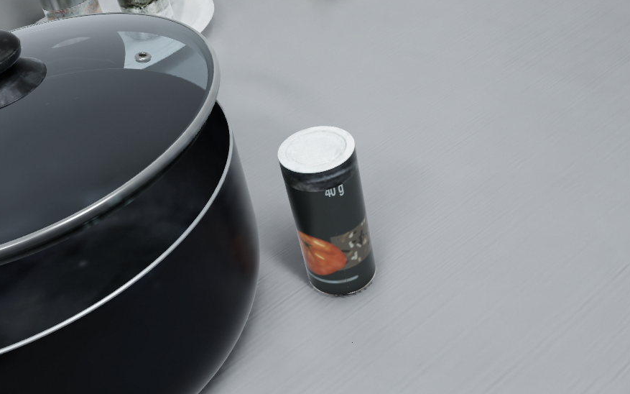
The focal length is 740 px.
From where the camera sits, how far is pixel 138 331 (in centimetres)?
31.4

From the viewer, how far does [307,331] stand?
1.339 feet

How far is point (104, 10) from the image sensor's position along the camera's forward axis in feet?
2.679

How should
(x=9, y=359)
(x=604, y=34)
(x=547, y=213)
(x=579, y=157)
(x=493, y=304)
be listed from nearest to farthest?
(x=9, y=359) < (x=493, y=304) < (x=547, y=213) < (x=579, y=157) < (x=604, y=34)

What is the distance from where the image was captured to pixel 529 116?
20.86 inches

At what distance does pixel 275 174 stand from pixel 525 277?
0.195 meters

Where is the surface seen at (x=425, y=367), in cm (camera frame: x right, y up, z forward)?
(5.5, -8.5, 37.7)

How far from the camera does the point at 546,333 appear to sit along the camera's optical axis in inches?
14.98

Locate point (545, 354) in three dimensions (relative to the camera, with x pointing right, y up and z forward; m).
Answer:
(0.113, -0.077, 0.371)

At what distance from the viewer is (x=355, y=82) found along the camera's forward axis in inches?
24.05

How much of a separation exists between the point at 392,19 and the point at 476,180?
0.261 metres

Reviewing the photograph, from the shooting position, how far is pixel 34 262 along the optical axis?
49.5 cm

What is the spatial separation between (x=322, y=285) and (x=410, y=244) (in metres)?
0.064

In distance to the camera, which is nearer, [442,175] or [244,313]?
[244,313]

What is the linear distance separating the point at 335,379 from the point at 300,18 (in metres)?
0.442

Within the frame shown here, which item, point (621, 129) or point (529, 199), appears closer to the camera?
point (529, 199)

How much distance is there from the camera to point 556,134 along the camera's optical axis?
507 millimetres
